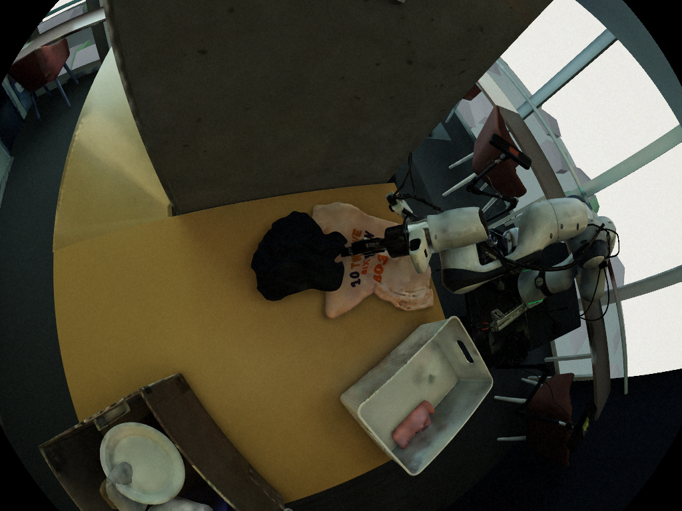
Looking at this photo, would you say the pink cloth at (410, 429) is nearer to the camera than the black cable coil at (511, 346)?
yes
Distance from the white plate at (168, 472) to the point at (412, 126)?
Roughly 99.2 centimetres.
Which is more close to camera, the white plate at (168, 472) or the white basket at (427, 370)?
Should be the white plate.
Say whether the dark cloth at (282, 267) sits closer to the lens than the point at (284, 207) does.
yes
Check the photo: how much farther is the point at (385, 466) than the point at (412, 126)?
The point at (385, 466) is farther by 63.6 centimetres.
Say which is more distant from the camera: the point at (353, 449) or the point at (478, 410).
I'd go with the point at (478, 410).
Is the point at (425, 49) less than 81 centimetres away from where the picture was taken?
yes
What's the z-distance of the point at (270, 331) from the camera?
That's 66.3 centimetres.
